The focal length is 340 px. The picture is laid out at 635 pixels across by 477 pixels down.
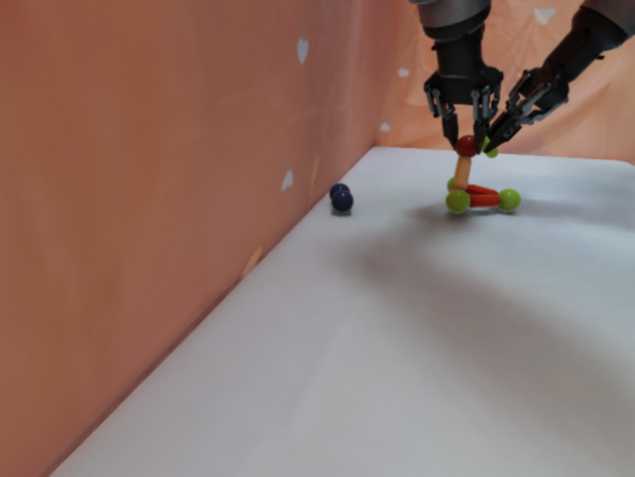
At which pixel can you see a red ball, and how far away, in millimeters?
(466, 149), 490 millimeters

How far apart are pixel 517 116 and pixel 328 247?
34.0cm

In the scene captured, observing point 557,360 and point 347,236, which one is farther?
point 347,236

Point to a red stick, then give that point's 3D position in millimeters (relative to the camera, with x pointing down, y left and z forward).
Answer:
[485,199], at (-58, -249, 499)

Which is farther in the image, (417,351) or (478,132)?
(478,132)

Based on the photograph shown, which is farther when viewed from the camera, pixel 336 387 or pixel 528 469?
pixel 336 387

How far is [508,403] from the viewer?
223mm

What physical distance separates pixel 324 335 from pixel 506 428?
0.452 ft

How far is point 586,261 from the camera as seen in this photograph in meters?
0.384

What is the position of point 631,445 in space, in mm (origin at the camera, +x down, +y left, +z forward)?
(122, -184, 198)

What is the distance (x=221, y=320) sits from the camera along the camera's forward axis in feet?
0.984

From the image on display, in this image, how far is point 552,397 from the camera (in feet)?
0.746

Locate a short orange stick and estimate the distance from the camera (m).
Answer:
(458, 183), 0.495 m

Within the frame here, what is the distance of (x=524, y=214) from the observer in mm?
509

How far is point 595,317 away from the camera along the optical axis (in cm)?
29.9

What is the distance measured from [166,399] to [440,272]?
0.283 meters

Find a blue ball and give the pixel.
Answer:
[341, 204]

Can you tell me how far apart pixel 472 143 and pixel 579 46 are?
16.5 cm

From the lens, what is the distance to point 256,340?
277 millimetres

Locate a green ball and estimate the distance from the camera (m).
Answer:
(509,201), 0.499 m

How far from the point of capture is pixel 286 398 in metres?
0.228

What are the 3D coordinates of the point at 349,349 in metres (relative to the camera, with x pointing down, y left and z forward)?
(0.088, -0.026, 0.268)
